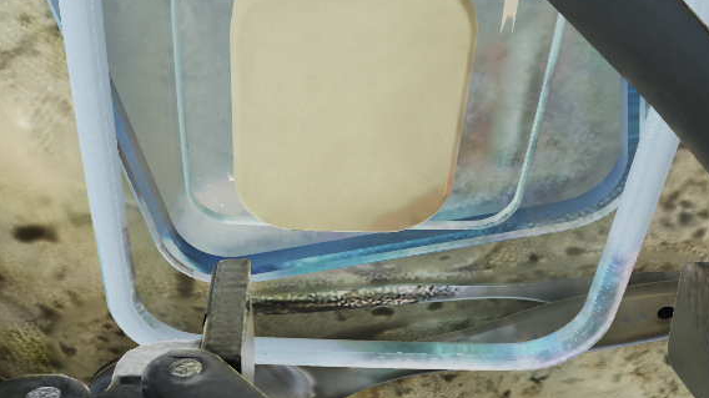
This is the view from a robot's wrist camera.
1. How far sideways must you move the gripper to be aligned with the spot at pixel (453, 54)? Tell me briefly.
It comes to 1 centimeter right.
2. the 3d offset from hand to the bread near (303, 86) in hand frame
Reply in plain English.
3 centimeters left, 2 centimeters up and 8 centimeters forward, relative to the hand.
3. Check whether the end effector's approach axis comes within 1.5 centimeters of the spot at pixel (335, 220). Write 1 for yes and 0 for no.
0
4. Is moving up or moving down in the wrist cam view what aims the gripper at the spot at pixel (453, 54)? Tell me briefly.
Go up.
